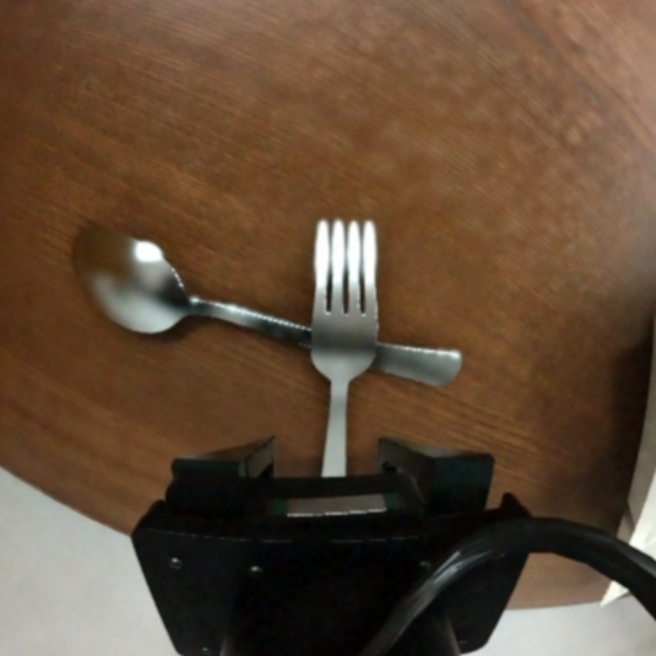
<question>to point at the spot at <545, 500> how must the gripper move in left right and up down</question>
<answer>right by 16.8 centimeters, then down by 8.4 centimeters</answer>
<question>sideways and vertical correction to aim the gripper at the spot at <630, 390>?</question>
<answer>right by 19.6 centimeters, then up by 1.4 centimeters</answer>
<question>In the approach direction, what's the distance between the fingertips and the spot at <630, 390>?</question>
<answer>1.0 centimeters</answer>
<question>Report fingertip-to-spot at <244, 384> range.</question>
<answer>5.1 centimeters</answer>
<question>Still short of the spot at <545, 500> after the jaws advance 2 centimeters straight ahead? Return a boolean.</question>
<answer>true</answer>
